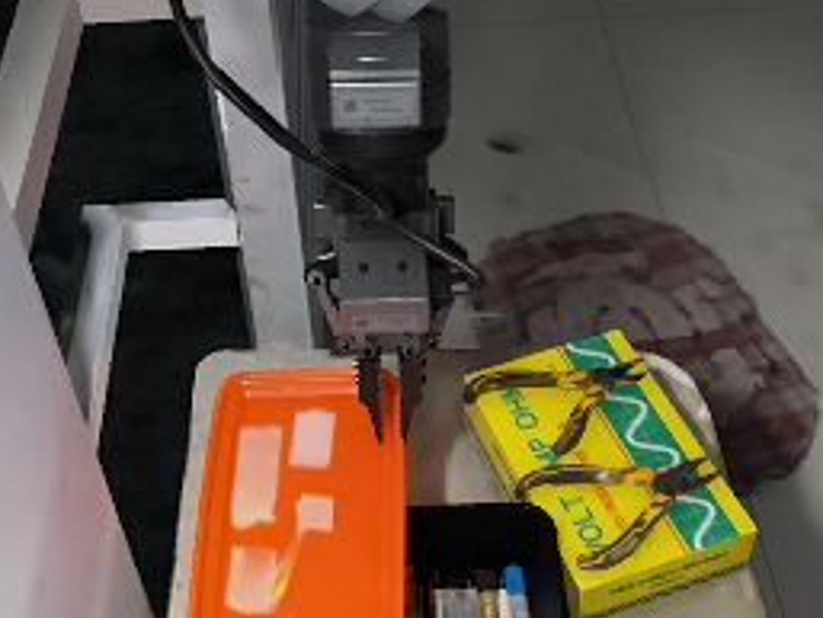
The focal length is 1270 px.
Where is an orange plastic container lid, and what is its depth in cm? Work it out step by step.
Pixel: (283, 462)
Edge pixels: (198, 513), (406, 513)
Apparent size = 406 - 198 = 208 px
Real size ≈ 12.0 cm
Depth = focal length · real size / apparent size = 1270 · 12.0 / 208 = 73.3 cm
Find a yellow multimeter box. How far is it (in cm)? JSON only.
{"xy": [709, 520], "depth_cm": 78.1}
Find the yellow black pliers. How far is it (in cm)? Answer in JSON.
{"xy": [667, 488], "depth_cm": 78.7}
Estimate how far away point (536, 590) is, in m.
0.78
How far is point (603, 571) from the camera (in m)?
0.76
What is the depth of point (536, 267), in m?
1.81
